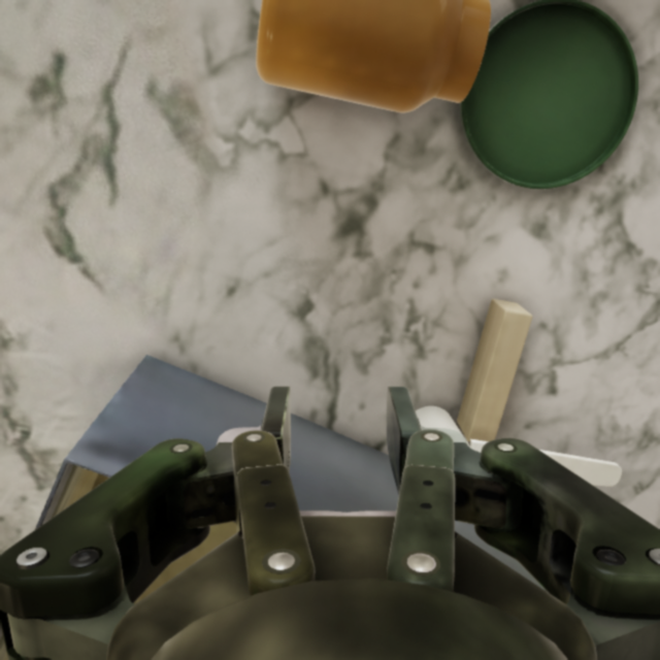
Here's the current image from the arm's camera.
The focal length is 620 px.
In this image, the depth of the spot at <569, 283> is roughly 0.336 meters.
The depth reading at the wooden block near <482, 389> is 0.327 meters.
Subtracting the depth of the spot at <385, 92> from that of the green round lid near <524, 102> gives 0.052 meters.
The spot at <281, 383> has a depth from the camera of 0.347 meters.
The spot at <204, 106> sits 0.301 meters from the camera.
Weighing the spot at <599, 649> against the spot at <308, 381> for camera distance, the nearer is the spot at <599, 649>.
